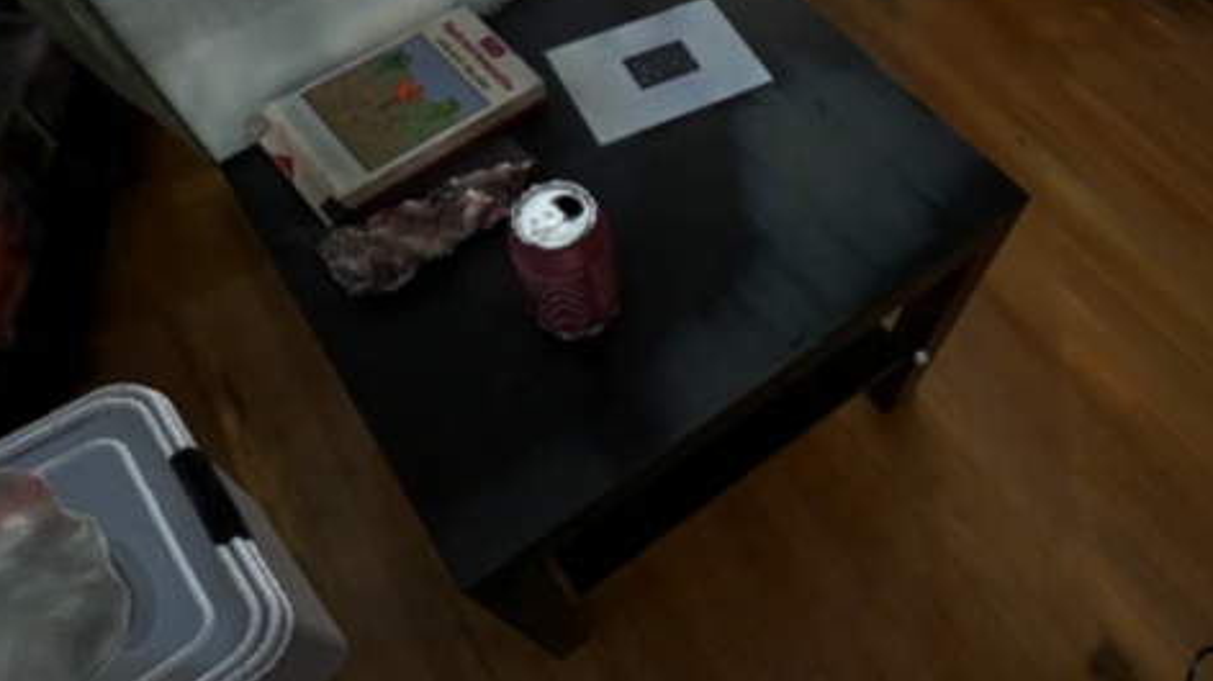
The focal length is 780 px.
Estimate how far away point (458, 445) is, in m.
0.56
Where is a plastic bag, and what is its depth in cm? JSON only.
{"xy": [32, 620], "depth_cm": 59.6}
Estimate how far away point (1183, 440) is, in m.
1.07
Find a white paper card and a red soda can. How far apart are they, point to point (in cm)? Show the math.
White paper card: pixel (674, 52), depth: about 75.7 cm
Red soda can: pixel (574, 247), depth: about 50.4 cm
Gap across the image: about 21.4 cm
Depth gap = 75.7 - 50.4 = 25.3 cm
Total distance = sqrt(gap across the image^2 + depth gap^2) = sqrt(21.4^2 + 25.3^2) = 33.1 cm
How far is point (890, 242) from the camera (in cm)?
65.9
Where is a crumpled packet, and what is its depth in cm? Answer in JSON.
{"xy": [371, 268], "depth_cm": 59.7}
